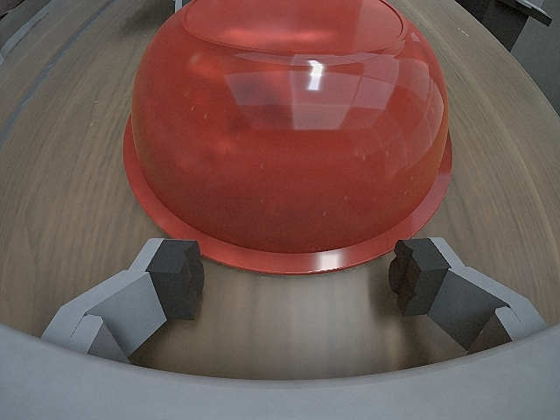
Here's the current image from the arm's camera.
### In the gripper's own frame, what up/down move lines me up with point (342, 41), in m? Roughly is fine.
Move 0.06 metres up.

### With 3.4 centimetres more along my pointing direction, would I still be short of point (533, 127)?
Yes.

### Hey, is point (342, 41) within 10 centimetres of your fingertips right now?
Yes.

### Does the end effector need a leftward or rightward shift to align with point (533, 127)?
Going by the photo, right.

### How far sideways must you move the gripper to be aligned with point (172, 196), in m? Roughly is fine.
Approximately 0.04 metres left.

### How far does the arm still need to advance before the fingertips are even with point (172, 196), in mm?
Something like 14 millimetres.

